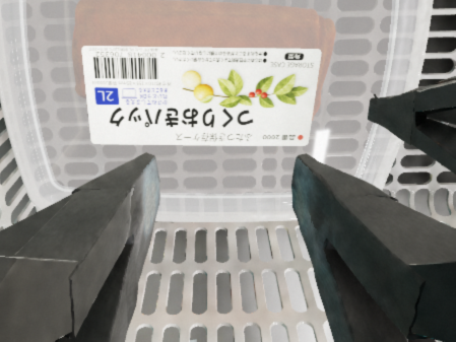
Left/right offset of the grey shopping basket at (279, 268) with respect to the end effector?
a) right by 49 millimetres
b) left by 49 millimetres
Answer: a
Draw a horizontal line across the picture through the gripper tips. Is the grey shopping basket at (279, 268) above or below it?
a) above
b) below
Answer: b
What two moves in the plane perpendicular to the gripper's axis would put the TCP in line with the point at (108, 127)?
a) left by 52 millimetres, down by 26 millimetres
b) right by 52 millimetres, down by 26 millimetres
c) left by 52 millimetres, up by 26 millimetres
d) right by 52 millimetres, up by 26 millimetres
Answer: a
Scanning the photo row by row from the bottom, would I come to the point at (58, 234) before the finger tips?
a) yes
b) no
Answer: a
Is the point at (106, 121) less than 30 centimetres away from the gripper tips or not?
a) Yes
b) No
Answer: a
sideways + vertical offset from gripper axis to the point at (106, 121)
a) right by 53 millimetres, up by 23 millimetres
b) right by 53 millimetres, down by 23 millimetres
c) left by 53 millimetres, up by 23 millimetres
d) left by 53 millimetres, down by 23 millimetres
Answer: d
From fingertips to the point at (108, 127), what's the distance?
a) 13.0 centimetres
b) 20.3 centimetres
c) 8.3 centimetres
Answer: a
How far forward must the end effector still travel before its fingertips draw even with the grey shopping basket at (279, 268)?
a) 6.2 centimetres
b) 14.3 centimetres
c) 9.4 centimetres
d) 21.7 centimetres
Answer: b
